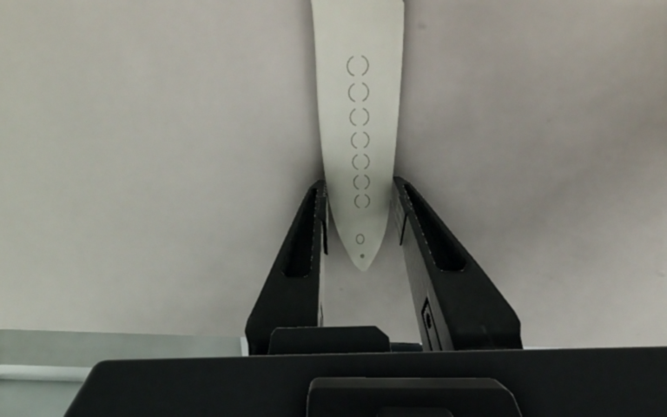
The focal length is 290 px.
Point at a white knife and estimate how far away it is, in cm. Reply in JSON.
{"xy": [376, 32], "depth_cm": 9.3}
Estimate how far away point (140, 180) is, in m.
0.12
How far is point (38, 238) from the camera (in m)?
0.13
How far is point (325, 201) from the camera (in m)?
0.10
